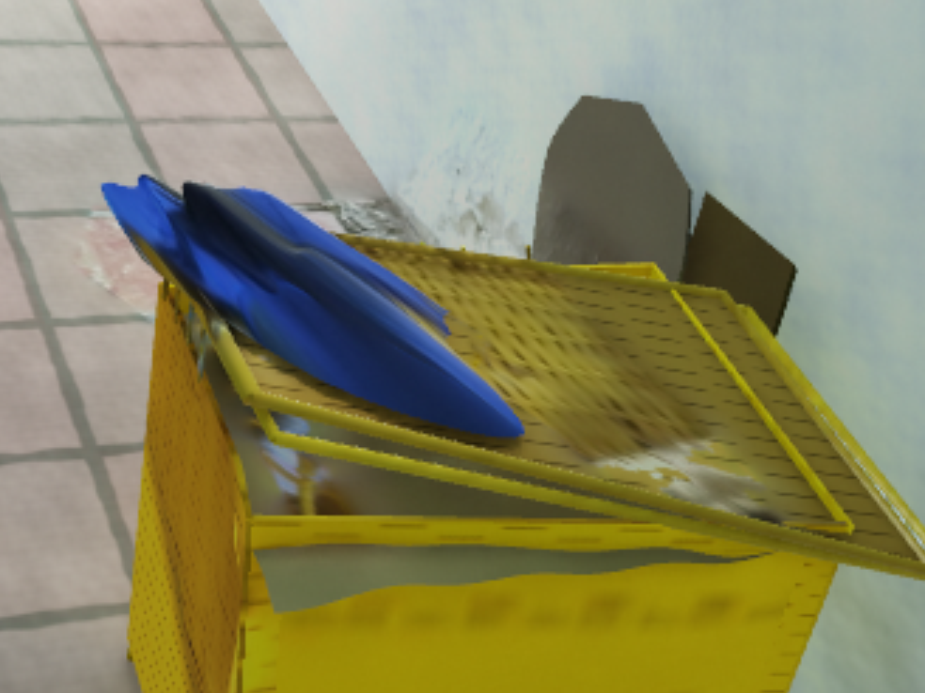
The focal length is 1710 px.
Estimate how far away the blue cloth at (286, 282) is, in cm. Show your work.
Actual span ~ 43.9 cm
Edge pixels: (138, 185), (521, 436)
Apparent span = sqrt((521 - 138)**2 + (436 - 185)**2) = 458 px
Distance from the camera = focal length * actual span / apparent span = 1710 * 43.9 / 458 = 163.9 cm
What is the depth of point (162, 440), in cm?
181.6
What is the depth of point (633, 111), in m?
2.292
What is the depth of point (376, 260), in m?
1.808
